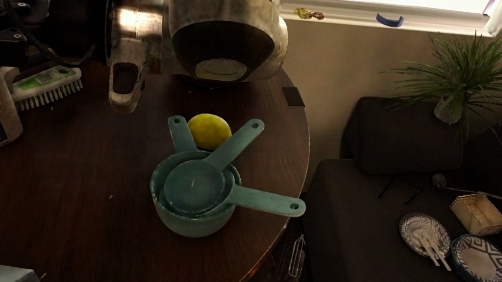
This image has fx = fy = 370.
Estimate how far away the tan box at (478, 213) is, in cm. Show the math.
Actual span: about 13.7 cm
Edge pixels: (464, 226), (492, 203)
Apparent span = sqrt((492 - 464)^2 + (226 - 203)^2) = 36 px
Depth = focal length * actual span / apparent span = 370 * 13.7 / 36 = 140.8 cm
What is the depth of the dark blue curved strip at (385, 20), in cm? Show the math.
Actual span: about 9.8 cm
Edge pixels: (376, 19), (403, 22)
Apparent span = sqrt((403 - 376)^2 + (22 - 19)^2) = 27 px
Depth = focal length * actual span / apparent span = 370 * 9.8 / 27 = 134.3 cm
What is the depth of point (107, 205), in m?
0.40
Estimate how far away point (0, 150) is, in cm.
44.0
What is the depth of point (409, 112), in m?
1.52
